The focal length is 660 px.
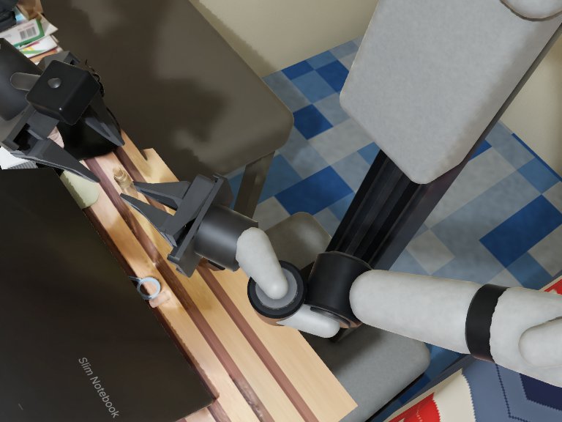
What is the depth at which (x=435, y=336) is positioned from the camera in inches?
22.20

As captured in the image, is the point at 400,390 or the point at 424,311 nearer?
the point at 424,311

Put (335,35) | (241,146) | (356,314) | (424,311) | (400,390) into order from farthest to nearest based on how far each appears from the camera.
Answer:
(335,35)
(400,390)
(241,146)
(356,314)
(424,311)

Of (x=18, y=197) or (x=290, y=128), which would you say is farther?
(x=290, y=128)

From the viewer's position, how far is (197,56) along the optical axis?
1258 mm

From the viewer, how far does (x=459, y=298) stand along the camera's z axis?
55.2cm

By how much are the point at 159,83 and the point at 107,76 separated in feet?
0.296

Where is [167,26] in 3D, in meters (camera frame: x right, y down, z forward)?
(-0.221, -0.357, 1.285)

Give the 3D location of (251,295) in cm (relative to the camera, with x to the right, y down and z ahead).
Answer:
(-2.9, 8.2, 63.9)

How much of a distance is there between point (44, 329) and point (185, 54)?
2.468 ft

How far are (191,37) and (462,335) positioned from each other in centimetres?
91.6

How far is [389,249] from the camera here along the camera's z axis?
1.163 metres

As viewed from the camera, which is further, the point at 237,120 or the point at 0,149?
the point at 237,120

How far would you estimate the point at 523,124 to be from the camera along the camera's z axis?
215.0 cm

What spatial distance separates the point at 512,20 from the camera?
2.013 feet

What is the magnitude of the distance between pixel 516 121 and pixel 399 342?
105.2 centimetres

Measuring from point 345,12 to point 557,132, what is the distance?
76.2cm

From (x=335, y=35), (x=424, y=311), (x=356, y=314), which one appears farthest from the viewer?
(x=335, y=35)

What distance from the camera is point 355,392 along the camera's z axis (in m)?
1.364

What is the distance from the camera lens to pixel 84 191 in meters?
0.816

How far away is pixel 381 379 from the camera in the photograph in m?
1.392

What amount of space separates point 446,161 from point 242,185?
696 mm

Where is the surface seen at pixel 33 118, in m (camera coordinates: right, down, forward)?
(-0.213, -0.080, 0.569)
